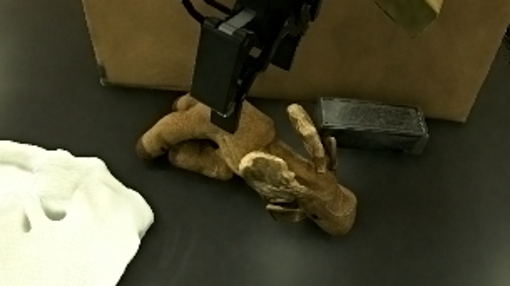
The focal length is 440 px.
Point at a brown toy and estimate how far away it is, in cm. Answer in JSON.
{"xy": [270, 168], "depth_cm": 35.2}
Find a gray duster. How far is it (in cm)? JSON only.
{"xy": [346, 119], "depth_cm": 45.2}
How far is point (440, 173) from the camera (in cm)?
43.9
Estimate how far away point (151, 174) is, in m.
0.446
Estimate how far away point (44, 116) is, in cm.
51.0
